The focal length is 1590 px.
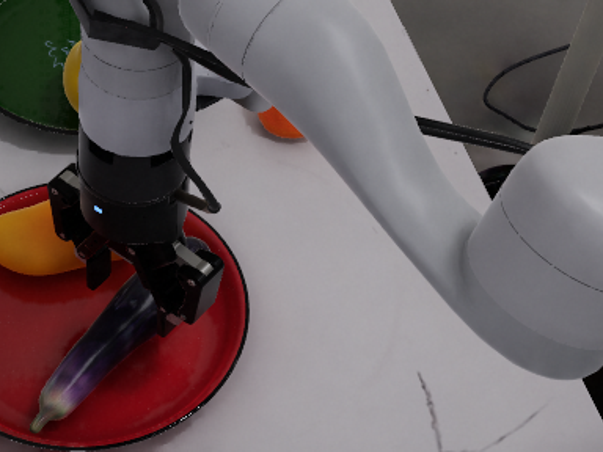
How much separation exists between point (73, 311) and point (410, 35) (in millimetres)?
1155

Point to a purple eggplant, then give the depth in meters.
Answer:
[127,328], 1.190 meters

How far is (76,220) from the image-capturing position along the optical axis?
3.849 ft

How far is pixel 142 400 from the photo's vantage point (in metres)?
1.189

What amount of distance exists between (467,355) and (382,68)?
465 millimetres

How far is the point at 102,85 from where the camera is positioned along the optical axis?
96.8 cm

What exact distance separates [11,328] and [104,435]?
0.387 feet

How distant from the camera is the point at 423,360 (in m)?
1.238

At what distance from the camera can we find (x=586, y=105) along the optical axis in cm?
222.5

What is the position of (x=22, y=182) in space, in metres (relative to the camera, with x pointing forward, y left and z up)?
(1.312, 0.229, 0.036)

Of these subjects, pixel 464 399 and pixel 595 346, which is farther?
pixel 464 399

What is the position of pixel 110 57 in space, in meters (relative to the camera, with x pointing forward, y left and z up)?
(0.944, 0.113, 0.100)

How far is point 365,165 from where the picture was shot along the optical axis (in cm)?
81.3

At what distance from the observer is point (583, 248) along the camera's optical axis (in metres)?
0.733

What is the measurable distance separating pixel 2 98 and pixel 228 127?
0.638 feet

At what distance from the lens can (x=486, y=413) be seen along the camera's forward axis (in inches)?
47.76

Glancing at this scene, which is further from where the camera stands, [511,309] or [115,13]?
[115,13]

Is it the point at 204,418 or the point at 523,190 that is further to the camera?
the point at 204,418
